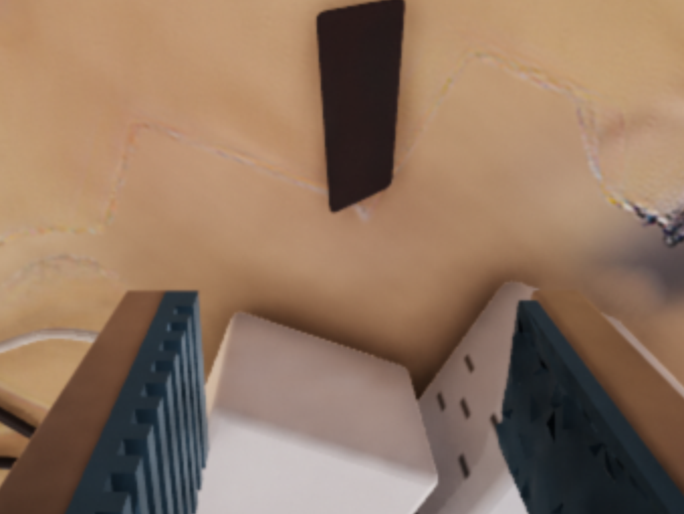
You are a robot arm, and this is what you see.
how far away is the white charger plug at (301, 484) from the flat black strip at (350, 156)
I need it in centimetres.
7.7 centimetres.
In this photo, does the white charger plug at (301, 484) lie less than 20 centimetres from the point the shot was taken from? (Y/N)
Y.
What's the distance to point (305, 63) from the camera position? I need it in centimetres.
15.1 centimetres.
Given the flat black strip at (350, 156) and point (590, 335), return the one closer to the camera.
Point (590, 335).
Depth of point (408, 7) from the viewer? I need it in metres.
0.148 metres.
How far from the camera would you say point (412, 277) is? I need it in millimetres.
174 millimetres.
